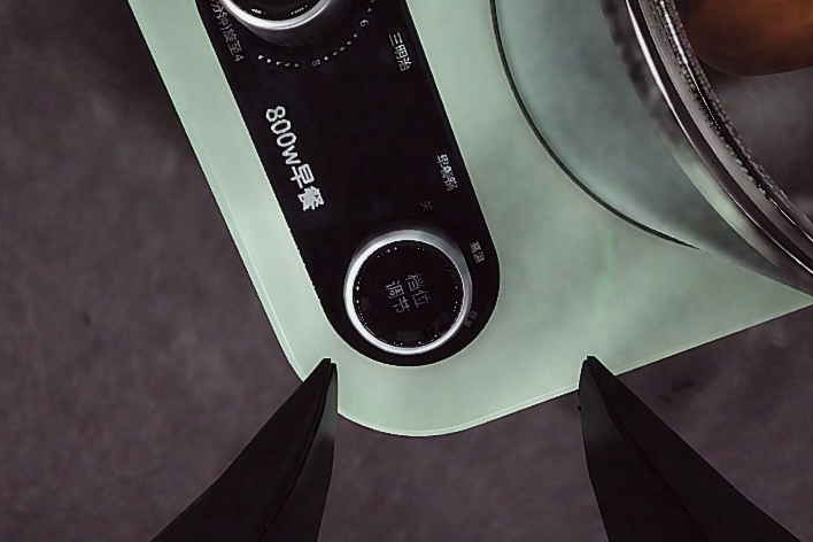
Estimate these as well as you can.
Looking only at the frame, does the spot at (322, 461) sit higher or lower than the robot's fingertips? Lower.
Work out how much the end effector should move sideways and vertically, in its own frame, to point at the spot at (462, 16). Right: 0.3 cm; up: 5.9 cm.
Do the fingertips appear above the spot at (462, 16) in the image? No.
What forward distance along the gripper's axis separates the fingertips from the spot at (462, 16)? ~7.4 cm.
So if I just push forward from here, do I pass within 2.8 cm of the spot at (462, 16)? No.
